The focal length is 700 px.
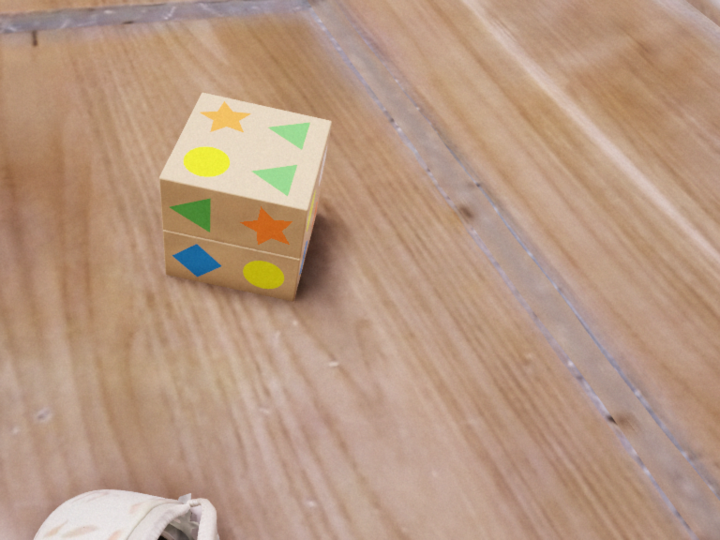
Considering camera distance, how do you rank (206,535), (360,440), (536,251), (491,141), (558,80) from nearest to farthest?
1. (206,535)
2. (360,440)
3. (536,251)
4. (491,141)
5. (558,80)

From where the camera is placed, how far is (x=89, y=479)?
21.2 cm

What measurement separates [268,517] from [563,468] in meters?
0.102

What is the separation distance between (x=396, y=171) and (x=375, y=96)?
58 millimetres

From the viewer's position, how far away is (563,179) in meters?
0.346

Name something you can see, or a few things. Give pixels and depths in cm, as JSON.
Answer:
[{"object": "puzzle cube", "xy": [243, 169], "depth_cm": 23.9}]

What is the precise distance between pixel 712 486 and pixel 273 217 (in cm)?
18.0

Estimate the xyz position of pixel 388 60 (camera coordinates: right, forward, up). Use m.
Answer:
(0.016, 0.389, 0.116)

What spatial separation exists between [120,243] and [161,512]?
0.418 feet

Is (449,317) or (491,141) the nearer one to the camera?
(449,317)

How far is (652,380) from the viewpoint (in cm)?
27.3

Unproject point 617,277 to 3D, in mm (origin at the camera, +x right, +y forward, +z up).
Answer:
(113, 307, -3)

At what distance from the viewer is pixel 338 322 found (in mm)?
265

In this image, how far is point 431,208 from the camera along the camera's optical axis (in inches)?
12.43

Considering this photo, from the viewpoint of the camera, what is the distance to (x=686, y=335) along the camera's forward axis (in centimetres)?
29.1

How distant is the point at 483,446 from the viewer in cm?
24.1

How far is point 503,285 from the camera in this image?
0.292 m

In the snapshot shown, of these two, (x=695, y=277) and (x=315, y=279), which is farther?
(x=695, y=277)
